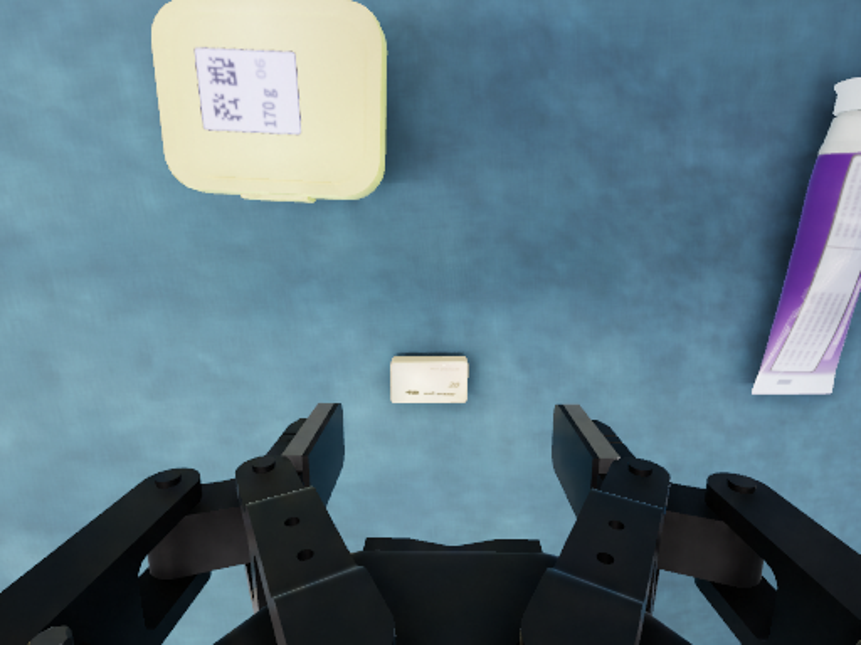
Is the small cream eraser block positioned less than 0.24 m from the arm's fingertips? Answer yes or no.
Answer:
Yes.
Which way should I jog the tool to line it up with the purple toothpaste tube located at x=806, y=314, left or right?
Answer:
Relative to the gripper, the purple toothpaste tube located at x=806, y=314 is on the right.
What is the two-direction offset between the gripper axis and pixel x=554, y=533?
Answer:
The planar move that aligns the end effector with pixel x=554, y=533 is 0.071 m right and 0.130 m down.
need to line up on pixel x=786, y=489, how much each way
Answer:
In the plane perpendicular to the gripper's axis, the tool must move to align with pixel x=786, y=489 by 0.214 m right and 0.098 m down.
